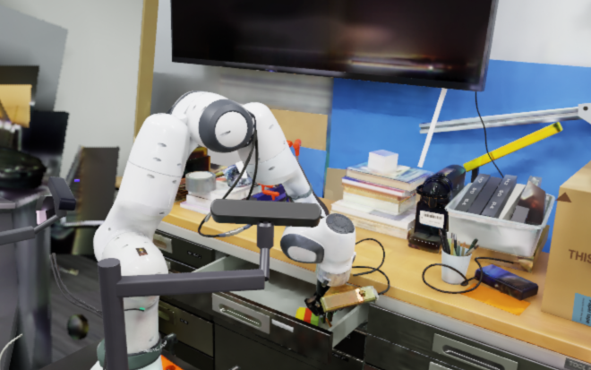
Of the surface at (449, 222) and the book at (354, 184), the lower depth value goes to the surface at (449, 222).
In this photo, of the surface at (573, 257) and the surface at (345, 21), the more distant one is the surface at (345, 21).
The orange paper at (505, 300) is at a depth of 4.5 feet.
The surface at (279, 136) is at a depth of 3.9 feet.
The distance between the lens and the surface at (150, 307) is 3.6 feet.
